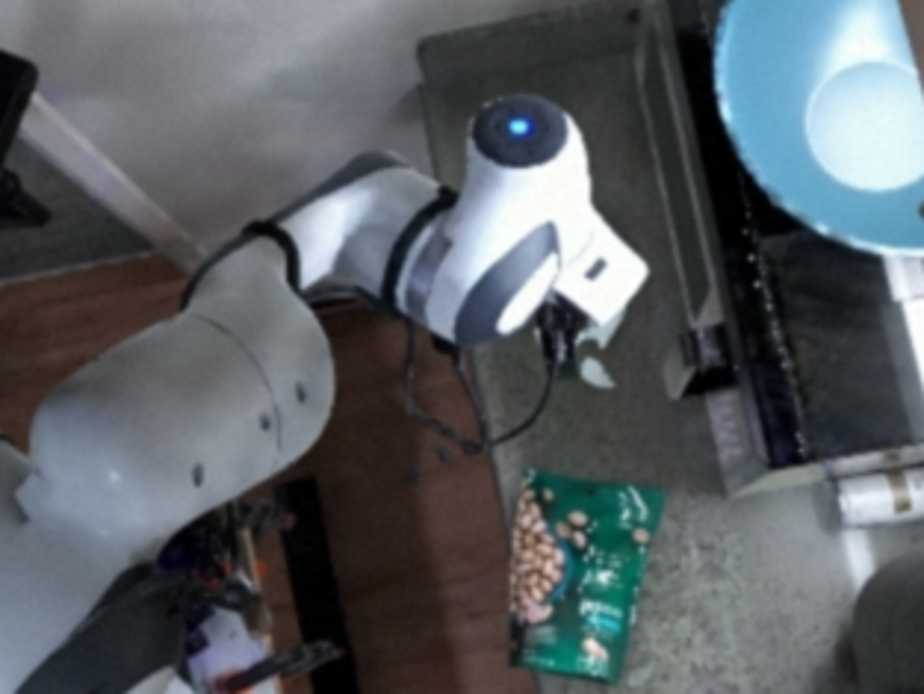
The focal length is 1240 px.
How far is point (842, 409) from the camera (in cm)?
99.2
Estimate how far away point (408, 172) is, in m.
0.919
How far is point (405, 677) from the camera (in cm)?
212.1
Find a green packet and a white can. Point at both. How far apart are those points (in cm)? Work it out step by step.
Green packet: pixel (612, 533), depth ≈ 126.3 cm
White can: pixel (895, 491), depth ≈ 120.2 cm
Offset across the image ≈ 27.3 cm
Depth offset = 126.3 − 120.2 = 6.1 cm
Total distance = √(offset across the image² + depth offset²) = √(27.3² + 6.1²) = 28.0 cm
